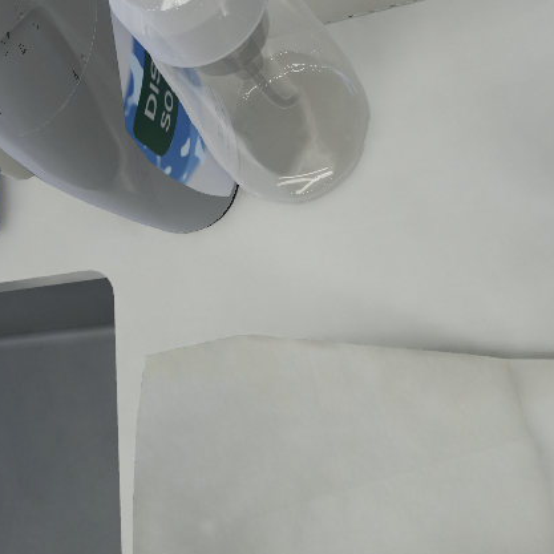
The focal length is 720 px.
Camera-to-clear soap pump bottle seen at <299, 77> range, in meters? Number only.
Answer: 0.232
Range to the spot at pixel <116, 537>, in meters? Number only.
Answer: 0.484
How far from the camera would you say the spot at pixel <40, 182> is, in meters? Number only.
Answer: 0.352
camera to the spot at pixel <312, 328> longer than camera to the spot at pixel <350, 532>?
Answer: yes
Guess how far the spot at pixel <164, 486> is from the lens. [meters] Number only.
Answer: 0.182
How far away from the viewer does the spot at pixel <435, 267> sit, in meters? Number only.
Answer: 0.291
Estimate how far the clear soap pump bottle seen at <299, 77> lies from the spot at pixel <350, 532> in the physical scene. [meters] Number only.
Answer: 0.141
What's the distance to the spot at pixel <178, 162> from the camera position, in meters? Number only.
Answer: 0.252
